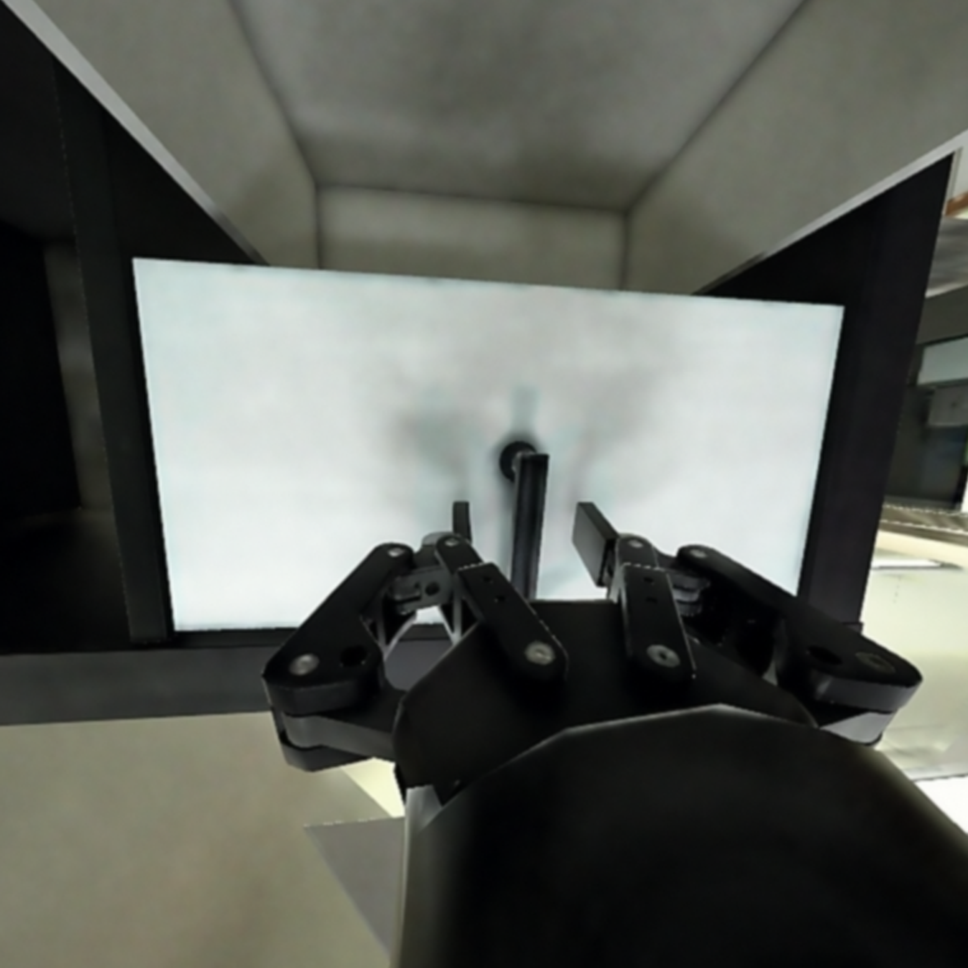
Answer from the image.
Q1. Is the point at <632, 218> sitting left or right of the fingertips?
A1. Right.

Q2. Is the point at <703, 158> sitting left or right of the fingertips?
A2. Right.

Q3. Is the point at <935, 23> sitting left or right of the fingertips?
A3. Right.

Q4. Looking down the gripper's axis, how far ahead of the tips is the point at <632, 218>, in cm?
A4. 26 centimetres.

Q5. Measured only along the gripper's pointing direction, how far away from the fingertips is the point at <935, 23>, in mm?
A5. 34 millimetres.

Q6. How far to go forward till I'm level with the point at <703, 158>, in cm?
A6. 16 centimetres.

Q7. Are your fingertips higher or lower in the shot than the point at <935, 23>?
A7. Lower.

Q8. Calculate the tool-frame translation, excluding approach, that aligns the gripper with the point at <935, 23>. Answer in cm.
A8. Right by 15 centimetres and up by 18 centimetres.

